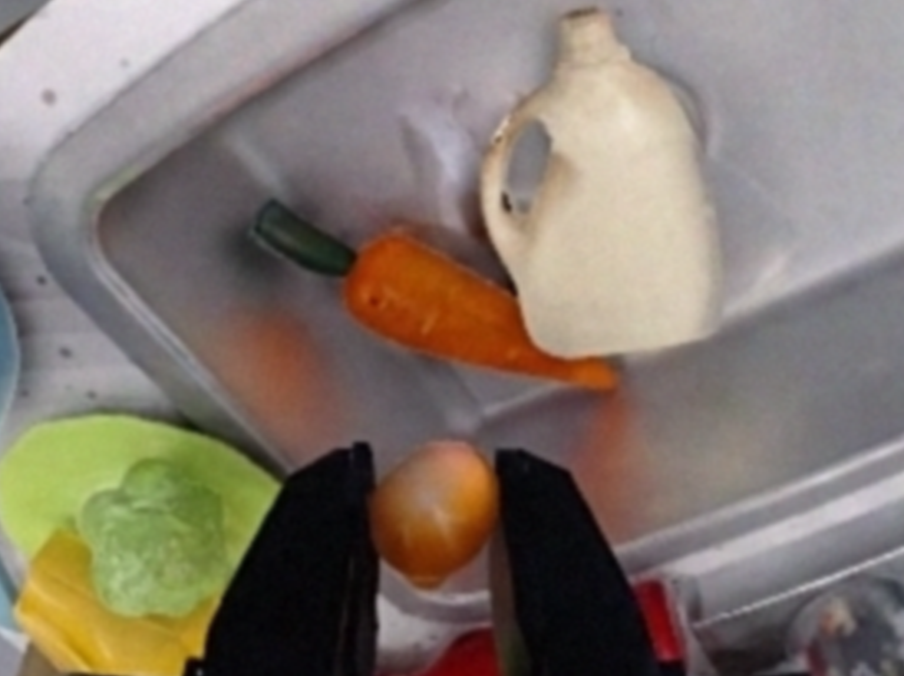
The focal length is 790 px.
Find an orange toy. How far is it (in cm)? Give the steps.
Pixel: (447, 522)
Edges: (386, 560), (488, 458)
Apparent span = sqrt((488 - 386)^2 + (560 - 458)^2) = 144 px
Physical span: about 2.0 cm
Depth = focal length * physical span / apparent span = 790 * 2.0 / 144 = 11.0 cm
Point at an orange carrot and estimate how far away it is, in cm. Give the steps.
Pixel: (473, 314)
Edges: (410, 349), (454, 260)
Apparent span = sqrt((454 - 410)^2 + (349 - 260)^2) = 99 px
Physical span: about 2.8 cm
Depth = focal length * physical span / apparent span = 790 * 2.8 / 99 = 22.3 cm
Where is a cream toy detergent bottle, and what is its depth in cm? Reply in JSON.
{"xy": [631, 192], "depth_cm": 18.8}
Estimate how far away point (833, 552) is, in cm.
21.8
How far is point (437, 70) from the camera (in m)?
0.200
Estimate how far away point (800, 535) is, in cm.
22.7
